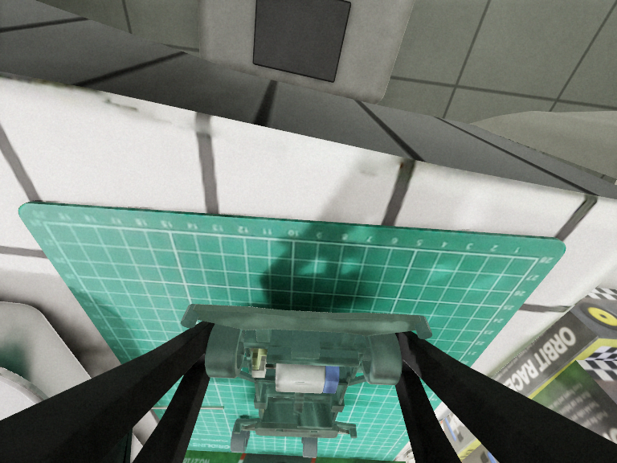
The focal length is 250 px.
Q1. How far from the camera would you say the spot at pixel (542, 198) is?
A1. approx. 9.2 centimeters

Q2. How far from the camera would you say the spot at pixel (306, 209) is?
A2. approx. 9.7 centimeters

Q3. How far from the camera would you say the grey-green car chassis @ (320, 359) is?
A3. approx. 9.1 centimeters

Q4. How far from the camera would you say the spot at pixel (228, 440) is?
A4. approx. 24.1 centimeters

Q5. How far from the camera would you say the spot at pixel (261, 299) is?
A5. approx. 12.4 centimeters

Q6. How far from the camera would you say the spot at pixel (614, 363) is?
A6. approx. 13.5 centimeters

